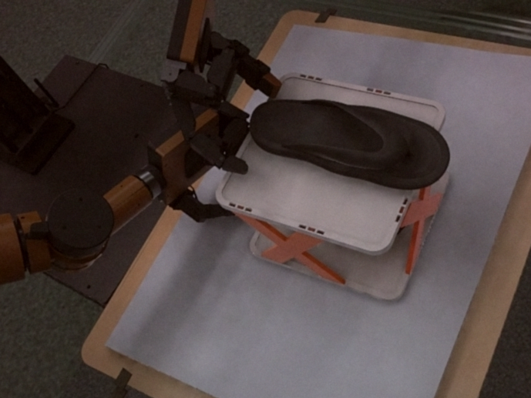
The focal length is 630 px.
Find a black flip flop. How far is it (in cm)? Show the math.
Location: (419, 148)
Edges: (252, 113), (448, 164)
Span in the image = sqrt((448 - 252)^2 + (164 - 113)^2) = 203 px
Real span: about 28.4 cm
Distance from the camera = focal length * real span / span in the image = 630 * 28.4 / 203 = 88.1 cm
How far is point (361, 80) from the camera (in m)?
1.144
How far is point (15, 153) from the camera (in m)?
1.526
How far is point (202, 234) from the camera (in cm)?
106.3
